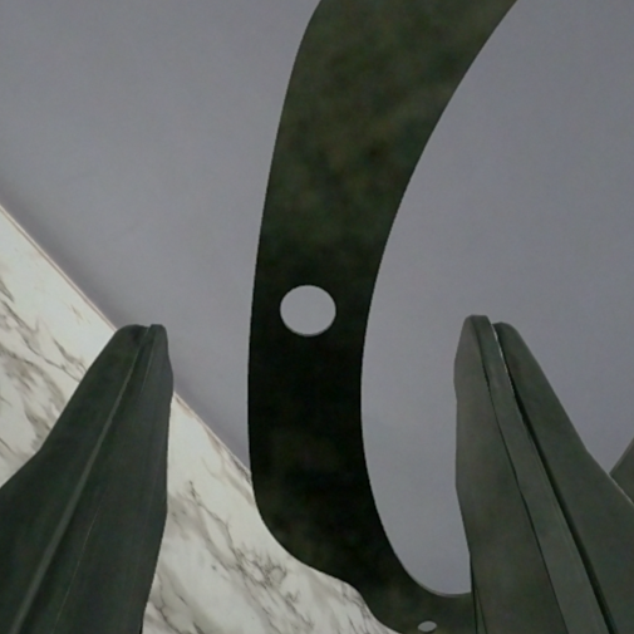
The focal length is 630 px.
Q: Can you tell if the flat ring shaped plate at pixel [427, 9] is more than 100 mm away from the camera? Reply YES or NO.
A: NO
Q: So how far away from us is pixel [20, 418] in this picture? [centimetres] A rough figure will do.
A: The z-distance from the camera to pixel [20, 418] is 39 cm.
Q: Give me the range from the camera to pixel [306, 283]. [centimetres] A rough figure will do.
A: Pixel [306, 283] lies at roughly 10 cm from the camera.
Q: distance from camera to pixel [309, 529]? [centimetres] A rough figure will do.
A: From where the picture was taken, pixel [309, 529] is about 12 cm away.
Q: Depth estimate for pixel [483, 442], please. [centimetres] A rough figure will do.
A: Seen from the camera, pixel [483, 442] lies at a depth of 9 cm.
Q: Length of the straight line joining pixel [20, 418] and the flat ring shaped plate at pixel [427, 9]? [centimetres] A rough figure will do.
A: The distance of pixel [20, 418] from the flat ring shaped plate at pixel [427, 9] is about 38 cm.
